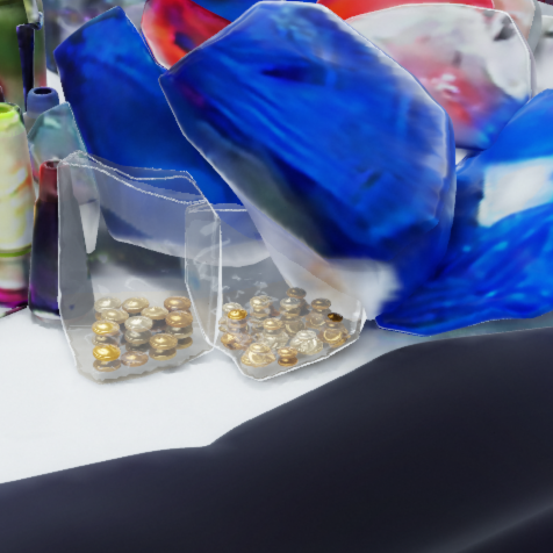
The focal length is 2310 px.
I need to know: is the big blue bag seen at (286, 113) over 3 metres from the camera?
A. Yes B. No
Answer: B
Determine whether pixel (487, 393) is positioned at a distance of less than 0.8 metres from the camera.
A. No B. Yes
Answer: A
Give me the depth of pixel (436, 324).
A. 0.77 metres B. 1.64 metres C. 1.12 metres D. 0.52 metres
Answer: B
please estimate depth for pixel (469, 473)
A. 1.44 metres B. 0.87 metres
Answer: A
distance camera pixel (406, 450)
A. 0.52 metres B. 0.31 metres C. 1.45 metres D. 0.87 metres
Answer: C
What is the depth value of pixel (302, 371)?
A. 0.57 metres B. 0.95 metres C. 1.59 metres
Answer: C
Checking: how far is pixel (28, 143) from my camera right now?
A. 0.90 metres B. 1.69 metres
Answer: B
